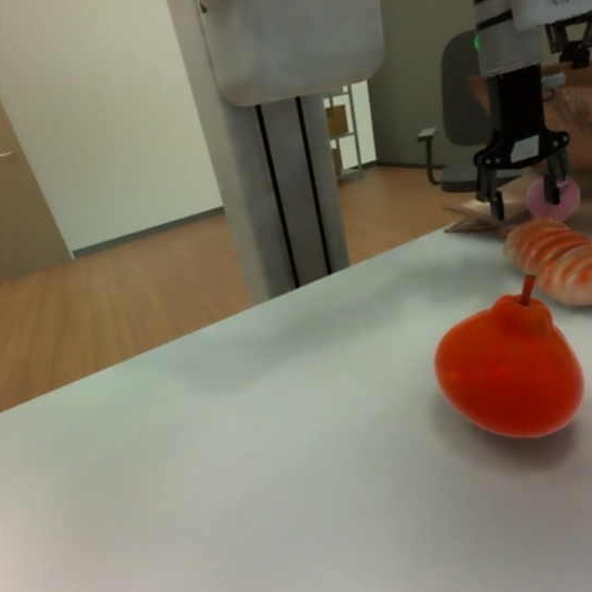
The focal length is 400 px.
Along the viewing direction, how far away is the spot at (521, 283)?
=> The camera's distance to the spot at (521, 283) comes out to 0.424 m.
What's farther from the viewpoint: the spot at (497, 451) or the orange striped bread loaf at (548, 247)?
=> When the spot at (497, 451) and the orange striped bread loaf at (548, 247) are compared by camera distance, the farther is the orange striped bread loaf at (548, 247).
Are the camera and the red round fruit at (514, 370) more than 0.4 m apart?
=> No
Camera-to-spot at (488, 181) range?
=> The camera's distance to the spot at (488, 181) comes out to 0.431 m.
